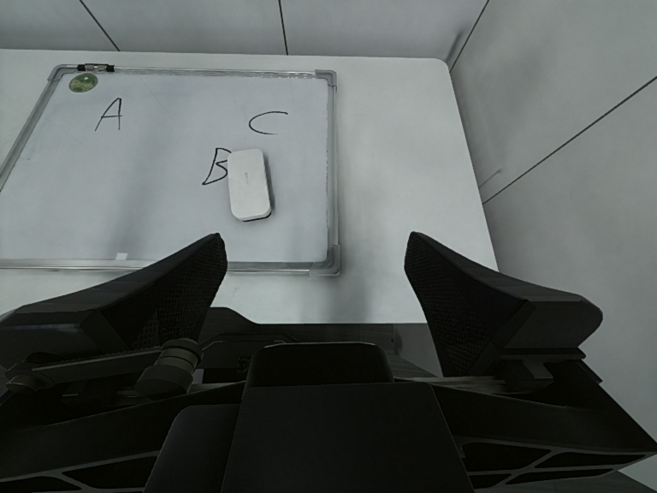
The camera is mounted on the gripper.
width of the white eraser at (253, 198) in scene:
6.1 centimetres.
